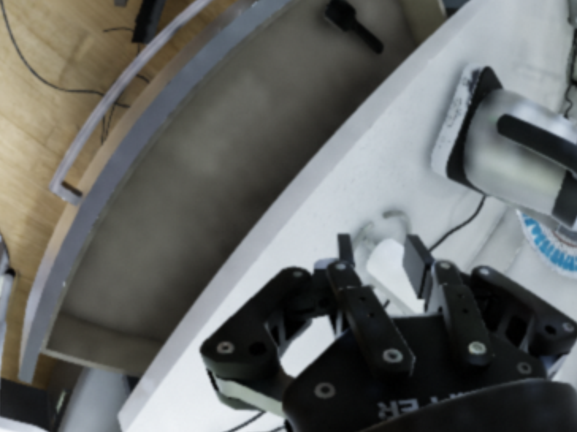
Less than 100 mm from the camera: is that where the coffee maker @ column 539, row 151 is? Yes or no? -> No
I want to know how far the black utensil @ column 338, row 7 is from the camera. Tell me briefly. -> Looks like 348 mm.
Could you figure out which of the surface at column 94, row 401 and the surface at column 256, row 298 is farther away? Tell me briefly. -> The surface at column 94, row 401, by depth.
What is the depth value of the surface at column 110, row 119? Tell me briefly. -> About 875 mm.
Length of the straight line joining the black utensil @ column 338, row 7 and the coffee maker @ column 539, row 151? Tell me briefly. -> About 329 mm apart.
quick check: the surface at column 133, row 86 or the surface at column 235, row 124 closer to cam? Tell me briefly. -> Pretty sure it's the surface at column 235, row 124.
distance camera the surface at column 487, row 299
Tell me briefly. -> 107 mm.
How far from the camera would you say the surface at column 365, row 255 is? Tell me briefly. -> Its depth is about 389 mm.
